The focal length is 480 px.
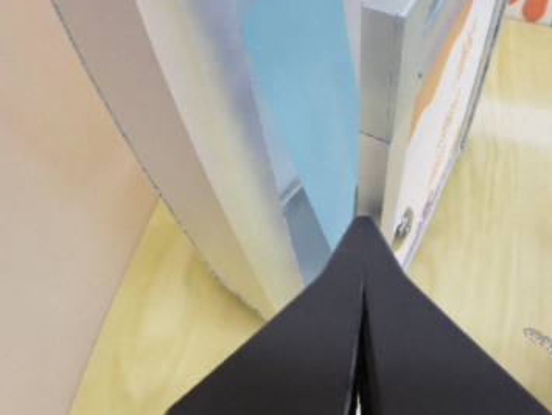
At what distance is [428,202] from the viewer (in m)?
0.275

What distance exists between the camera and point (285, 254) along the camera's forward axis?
0.536ft

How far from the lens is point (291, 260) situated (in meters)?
0.172

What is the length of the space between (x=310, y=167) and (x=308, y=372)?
0.166 m

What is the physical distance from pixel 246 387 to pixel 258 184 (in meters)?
0.074

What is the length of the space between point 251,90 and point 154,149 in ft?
0.233

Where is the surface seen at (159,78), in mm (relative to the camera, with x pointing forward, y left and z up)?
(99, 26, 27)

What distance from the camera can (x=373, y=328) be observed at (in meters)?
0.064

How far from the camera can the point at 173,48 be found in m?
0.081

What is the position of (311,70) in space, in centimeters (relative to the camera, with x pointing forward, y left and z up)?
(20.6, -1.5, 6.0)

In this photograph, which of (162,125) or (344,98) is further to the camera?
(344,98)

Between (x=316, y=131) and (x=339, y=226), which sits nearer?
(x=316, y=131)

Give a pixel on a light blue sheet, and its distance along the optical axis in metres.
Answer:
[325, 148], 0.238 metres

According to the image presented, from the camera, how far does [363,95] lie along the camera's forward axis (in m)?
0.077

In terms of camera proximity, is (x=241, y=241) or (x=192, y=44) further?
(x=241, y=241)

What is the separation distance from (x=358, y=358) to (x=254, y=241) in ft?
0.197

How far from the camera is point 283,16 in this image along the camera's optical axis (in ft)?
0.542

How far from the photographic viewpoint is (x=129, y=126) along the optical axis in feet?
0.528
